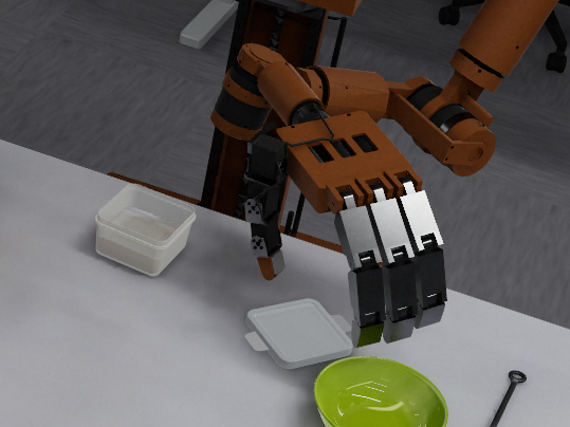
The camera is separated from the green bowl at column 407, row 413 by 1.7 m.
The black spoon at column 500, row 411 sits 1.7 m from the camera.
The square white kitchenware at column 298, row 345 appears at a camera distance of 1.8 m.
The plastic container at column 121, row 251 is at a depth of 1.8 m.
